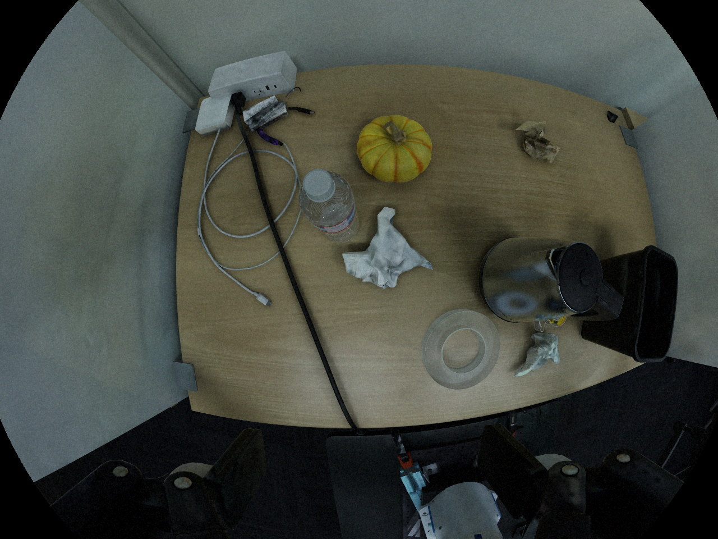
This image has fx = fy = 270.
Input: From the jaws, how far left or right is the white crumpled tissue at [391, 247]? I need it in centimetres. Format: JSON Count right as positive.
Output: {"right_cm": 4.3}
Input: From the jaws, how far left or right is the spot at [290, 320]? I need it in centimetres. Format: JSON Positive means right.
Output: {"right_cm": -11.9}
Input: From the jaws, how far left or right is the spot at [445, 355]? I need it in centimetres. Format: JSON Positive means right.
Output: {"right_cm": 13.6}
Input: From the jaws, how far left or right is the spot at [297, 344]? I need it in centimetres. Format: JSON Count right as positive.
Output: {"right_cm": -10.7}
